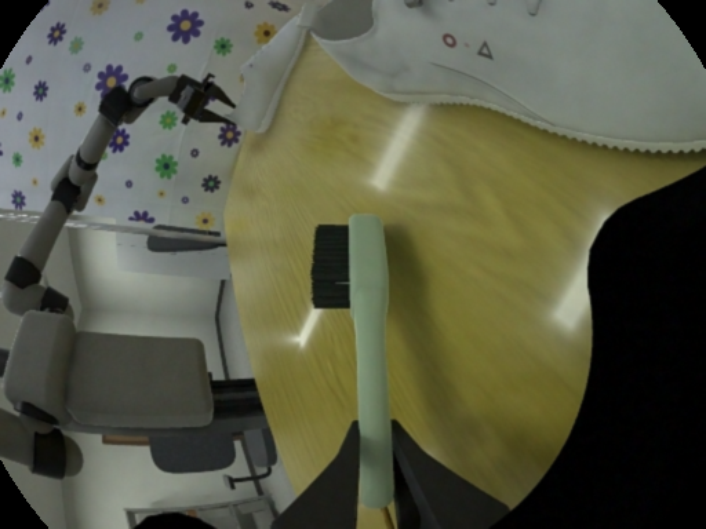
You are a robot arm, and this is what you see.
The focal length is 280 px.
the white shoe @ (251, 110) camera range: 43.0 centimetres
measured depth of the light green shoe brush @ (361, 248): 14.3 centimetres
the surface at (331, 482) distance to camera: 6.3 centimetres
